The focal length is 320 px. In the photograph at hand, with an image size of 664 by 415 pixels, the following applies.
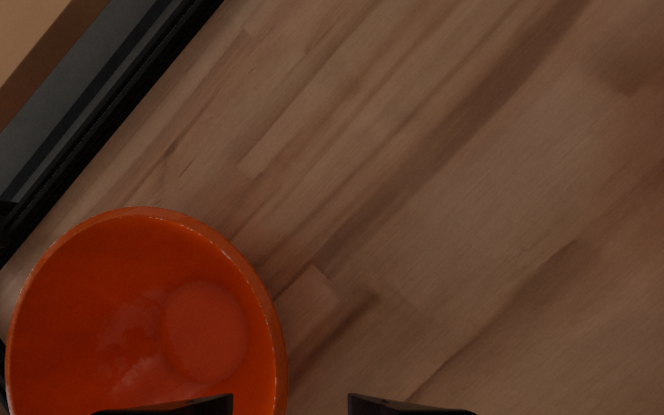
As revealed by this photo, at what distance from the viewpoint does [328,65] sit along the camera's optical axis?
310mm

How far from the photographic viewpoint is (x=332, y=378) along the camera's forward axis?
0.902 ft

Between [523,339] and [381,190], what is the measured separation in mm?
163

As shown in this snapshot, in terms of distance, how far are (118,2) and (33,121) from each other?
0.687 m

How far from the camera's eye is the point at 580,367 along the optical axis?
257mm

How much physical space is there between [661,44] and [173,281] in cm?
45.3

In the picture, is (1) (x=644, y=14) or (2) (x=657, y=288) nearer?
(2) (x=657, y=288)

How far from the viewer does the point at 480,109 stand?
0.289 metres

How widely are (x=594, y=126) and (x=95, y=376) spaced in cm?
46.6

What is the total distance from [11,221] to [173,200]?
7.53 inches

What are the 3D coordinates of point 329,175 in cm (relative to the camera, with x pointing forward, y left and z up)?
(29.7, 0.5, 2.9)

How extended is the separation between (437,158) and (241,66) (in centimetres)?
21.1

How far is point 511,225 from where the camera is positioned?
275 mm

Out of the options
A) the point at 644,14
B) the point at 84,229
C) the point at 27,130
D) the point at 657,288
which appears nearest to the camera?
the point at 84,229

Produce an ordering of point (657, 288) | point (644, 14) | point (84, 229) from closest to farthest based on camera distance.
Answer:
point (84, 229) < point (657, 288) < point (644, 14)

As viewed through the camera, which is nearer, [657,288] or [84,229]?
[84,229]

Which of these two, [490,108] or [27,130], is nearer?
[490,108]

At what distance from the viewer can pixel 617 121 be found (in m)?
0.277

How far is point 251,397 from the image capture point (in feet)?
0.829

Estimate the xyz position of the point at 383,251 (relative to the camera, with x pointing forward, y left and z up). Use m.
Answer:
(0.284, -0.043, -0.039)

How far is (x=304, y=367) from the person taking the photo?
0.914 feet

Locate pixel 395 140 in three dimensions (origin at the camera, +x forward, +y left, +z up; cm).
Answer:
(29.4, -5.4, 5.9)

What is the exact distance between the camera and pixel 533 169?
0.279 m
